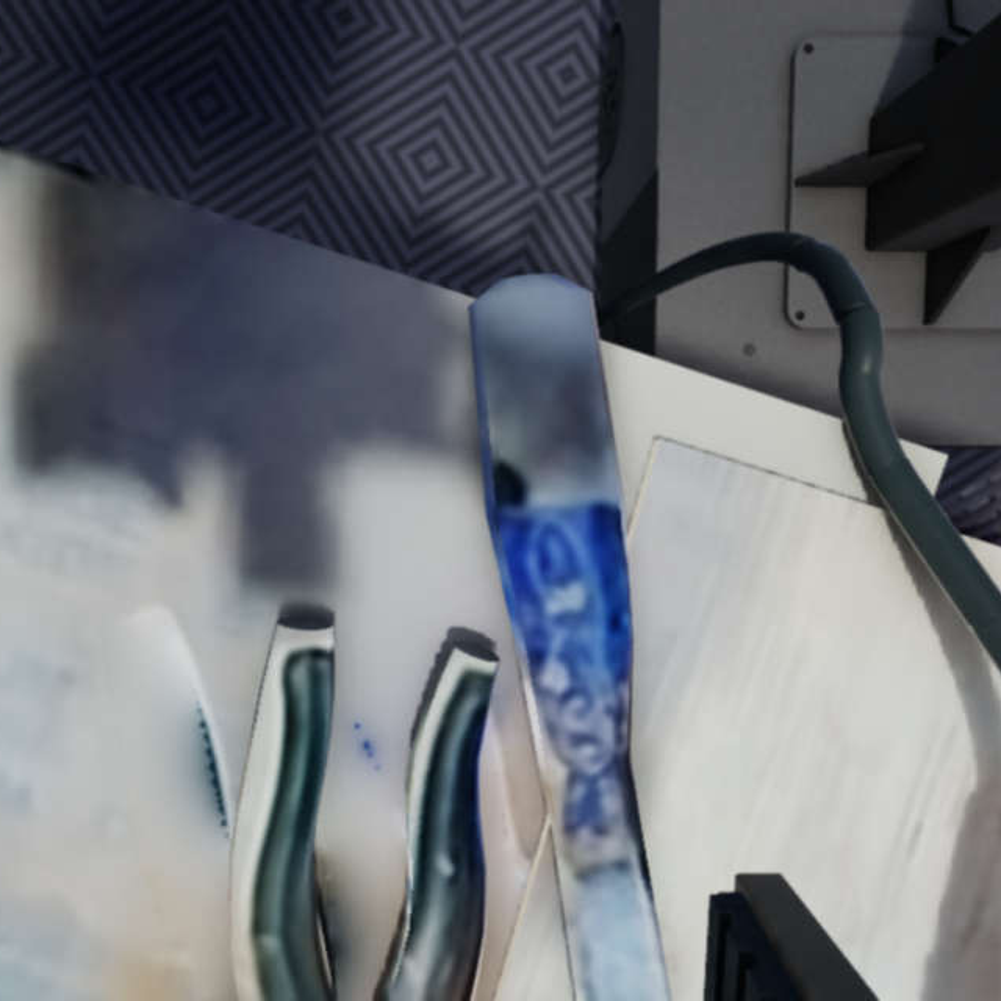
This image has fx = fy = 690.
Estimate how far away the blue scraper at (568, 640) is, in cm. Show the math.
Actual span: about 3.2 cm
Opposite edges: (516, 645), (633, 634)
Span in the image = sqrt((633 - 516)^2 + (645 - 634)^2) = 118 px
Distance from the camera = focal length * actual span / span in the image = 690 * 3.2 / 118 = 18.7 cm
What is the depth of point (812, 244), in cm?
22.0
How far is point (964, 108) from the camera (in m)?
0.505
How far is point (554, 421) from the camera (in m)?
0.183
